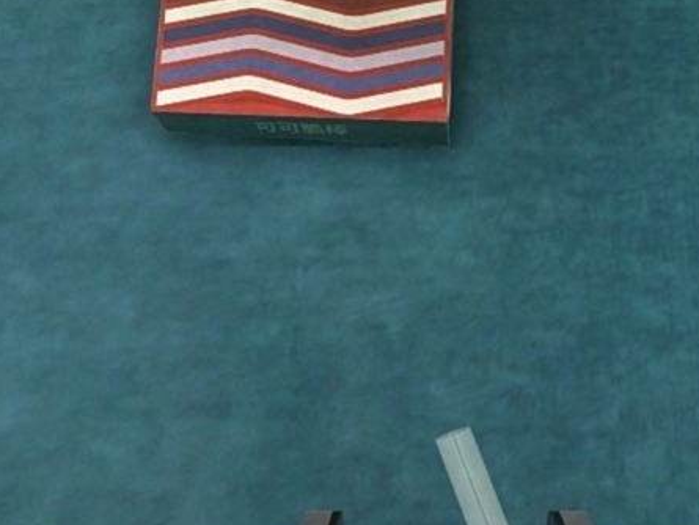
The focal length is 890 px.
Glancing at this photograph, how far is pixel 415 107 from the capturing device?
283 mm

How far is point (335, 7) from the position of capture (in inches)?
11.71

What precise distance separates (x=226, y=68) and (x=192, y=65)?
12mm

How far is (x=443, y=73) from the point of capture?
0.285 metres

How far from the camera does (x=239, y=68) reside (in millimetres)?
296

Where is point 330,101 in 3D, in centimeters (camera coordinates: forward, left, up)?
(28.8, 0.6, 5.2)

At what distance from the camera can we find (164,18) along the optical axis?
30.5 cm

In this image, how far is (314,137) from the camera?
0.301m

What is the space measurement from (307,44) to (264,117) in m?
0.028

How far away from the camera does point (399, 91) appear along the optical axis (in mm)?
285

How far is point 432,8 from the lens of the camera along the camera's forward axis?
0.959ft

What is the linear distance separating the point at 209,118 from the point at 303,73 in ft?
0.113

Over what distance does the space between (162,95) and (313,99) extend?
50mm

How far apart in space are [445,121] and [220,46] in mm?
80

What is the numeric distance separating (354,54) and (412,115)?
0.097 ft

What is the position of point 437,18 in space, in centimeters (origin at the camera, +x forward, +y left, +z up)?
(29.1, -2.9, 8.0)

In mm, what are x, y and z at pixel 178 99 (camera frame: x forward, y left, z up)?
(295, 55, 53)

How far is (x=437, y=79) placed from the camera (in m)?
0.285
